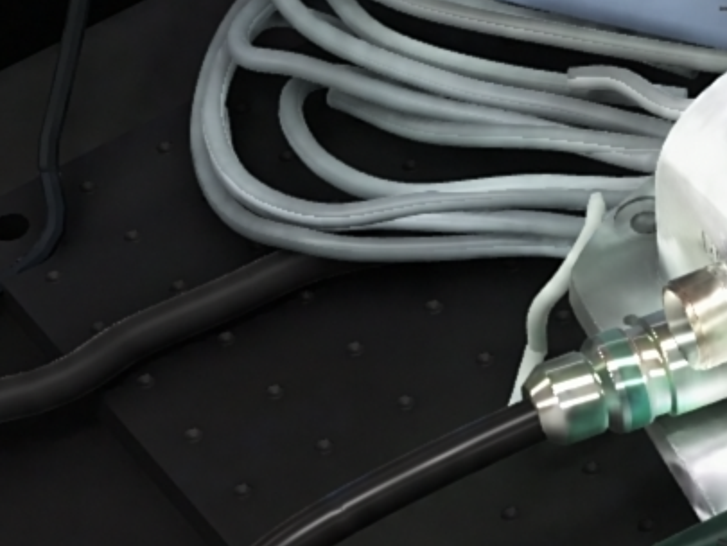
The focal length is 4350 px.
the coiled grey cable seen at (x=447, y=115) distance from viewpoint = 1.20 m
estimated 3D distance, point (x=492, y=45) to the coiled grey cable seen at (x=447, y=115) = 0.06 m
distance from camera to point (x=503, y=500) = 1.13 m
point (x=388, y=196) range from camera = 1.18 m
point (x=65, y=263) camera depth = 1.21 m
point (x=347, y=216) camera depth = 1.18 m
